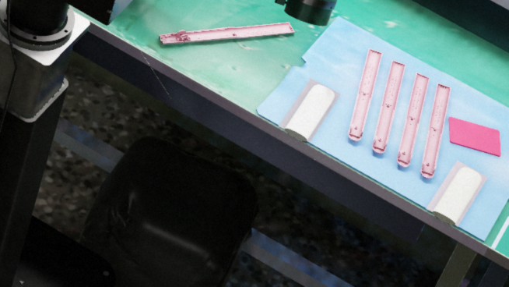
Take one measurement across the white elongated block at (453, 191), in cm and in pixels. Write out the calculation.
Actual span ≈ 6.7 cm
Endpoints: (441, 184), (472, 203)
Span in the image = √((472 - 441)² + (203 - 184)²) = 36 px
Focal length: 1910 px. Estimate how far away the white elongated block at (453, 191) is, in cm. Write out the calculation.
Distance from the camera = focal length × actual span / span in the image = 1910 × 6.7 / 36 = 355.5 cm
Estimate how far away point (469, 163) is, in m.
3.665
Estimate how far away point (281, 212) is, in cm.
472.3
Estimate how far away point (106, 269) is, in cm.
395.4
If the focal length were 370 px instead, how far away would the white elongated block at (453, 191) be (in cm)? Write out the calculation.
Distance from the camera = focal length × actual span / span in the image = 370 × 6.7 / 36 = 68.9 cm
